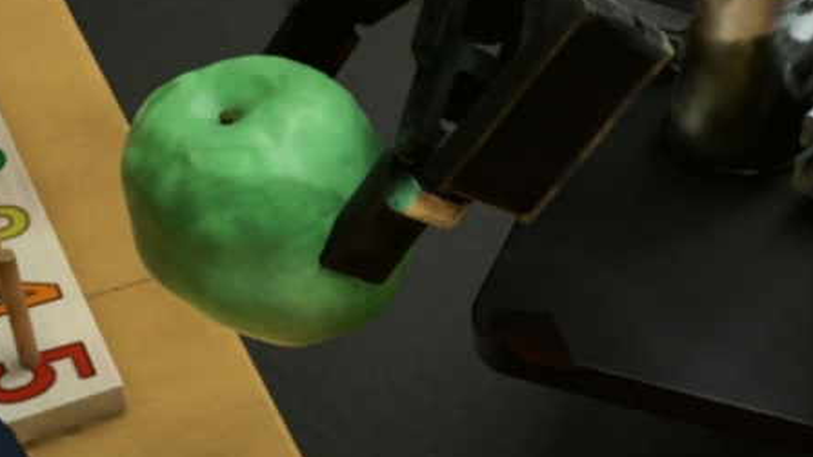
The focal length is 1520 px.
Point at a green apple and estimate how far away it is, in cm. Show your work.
Position in the image: (277, 146)
Endpoints: (226, 60), (298, 345)
Apparent size = sqrt((298 - 226)**2 + (345 - 60)**2) = 294 px
True size ~ 8.1 cm
Distance from the camera = focal length * true size / apparent size = 1520 * 8.1 / 294 = 41.9 cm
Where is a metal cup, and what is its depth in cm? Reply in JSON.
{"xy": [741, 40], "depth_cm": 63.9}
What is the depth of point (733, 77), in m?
0.649
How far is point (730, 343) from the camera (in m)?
0.591
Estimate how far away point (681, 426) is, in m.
1.566
